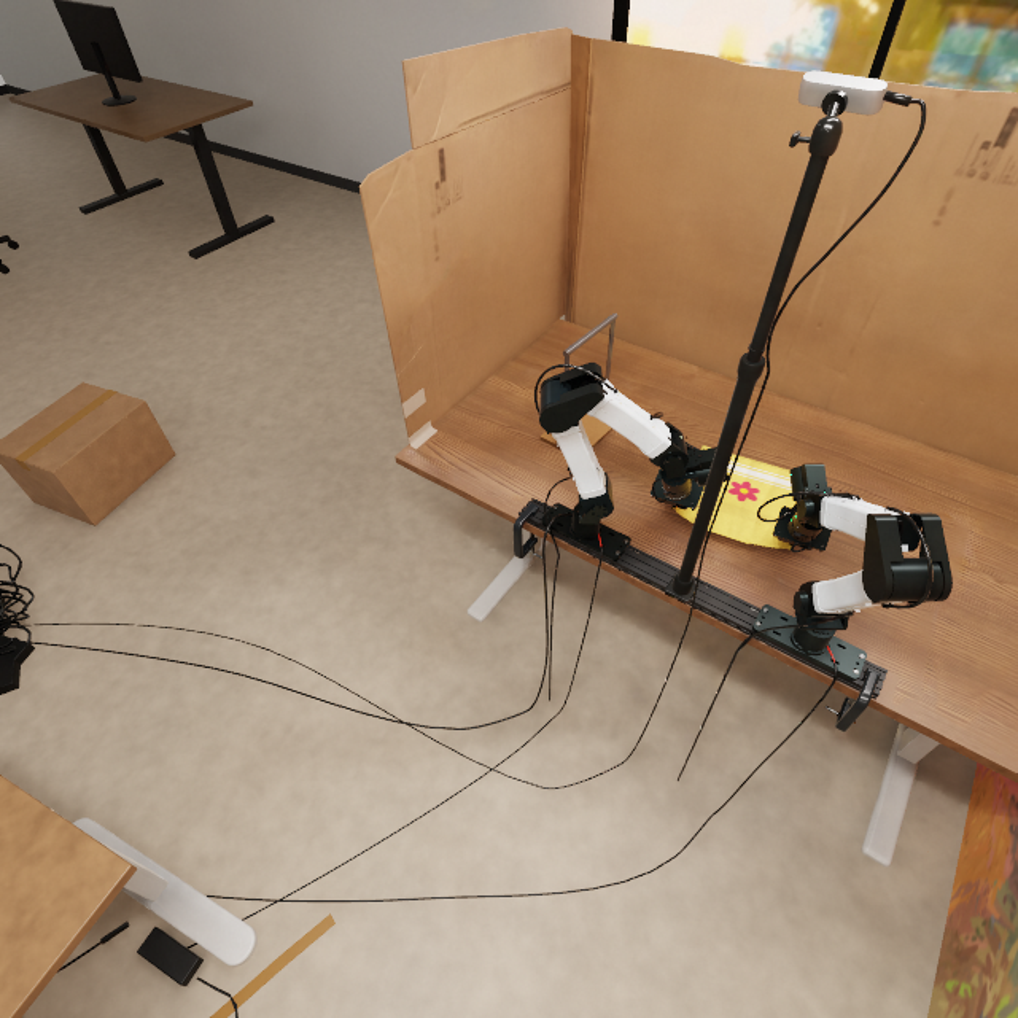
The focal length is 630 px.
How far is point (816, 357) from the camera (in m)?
1.662
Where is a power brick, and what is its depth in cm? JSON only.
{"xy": [175, 961], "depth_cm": 150.9}
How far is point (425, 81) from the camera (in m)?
1.236
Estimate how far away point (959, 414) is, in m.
1.538
